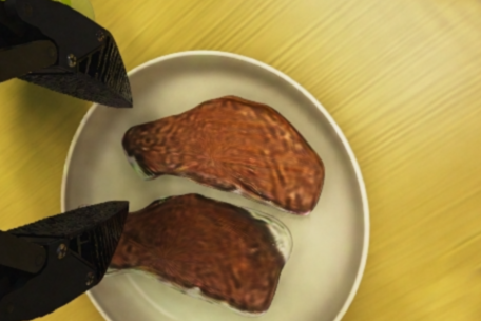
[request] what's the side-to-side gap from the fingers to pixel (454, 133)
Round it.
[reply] right 20 cm
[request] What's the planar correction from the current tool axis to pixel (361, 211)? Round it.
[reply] right 14 cm, then down 3 cm
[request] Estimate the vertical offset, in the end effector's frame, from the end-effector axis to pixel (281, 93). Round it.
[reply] up 4 cm
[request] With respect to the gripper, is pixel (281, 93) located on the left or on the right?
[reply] right
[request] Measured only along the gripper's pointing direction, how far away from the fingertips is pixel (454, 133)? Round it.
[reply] 3 cm
